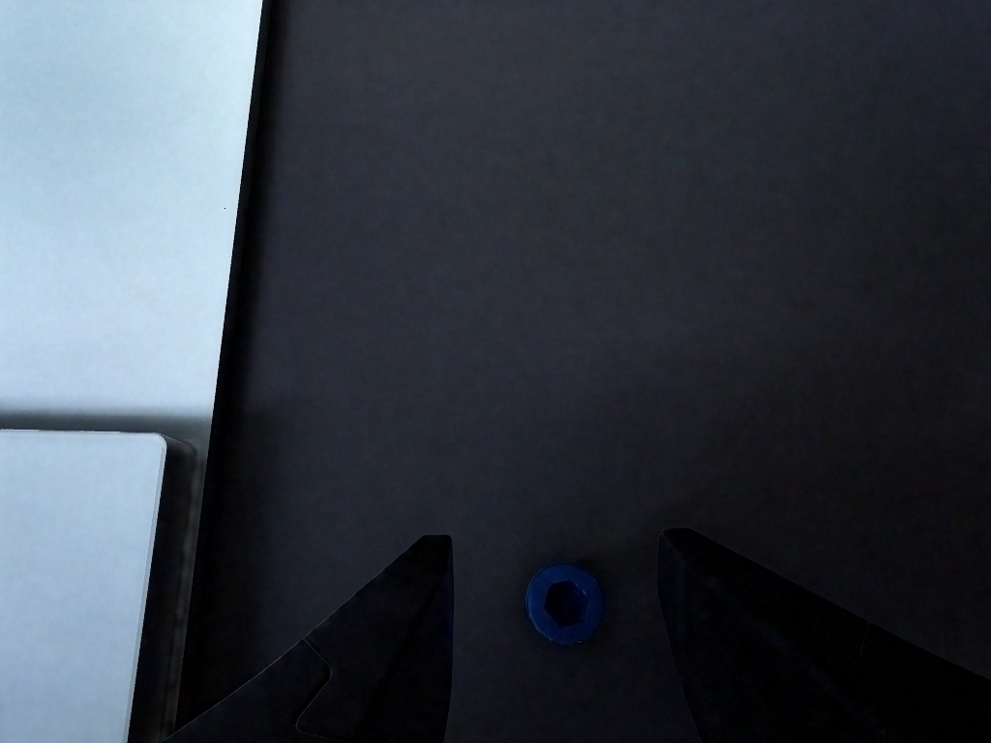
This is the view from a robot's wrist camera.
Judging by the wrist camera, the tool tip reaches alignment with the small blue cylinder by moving down.
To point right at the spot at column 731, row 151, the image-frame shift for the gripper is up.
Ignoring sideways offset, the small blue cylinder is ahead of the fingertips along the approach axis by 1.4 cm.
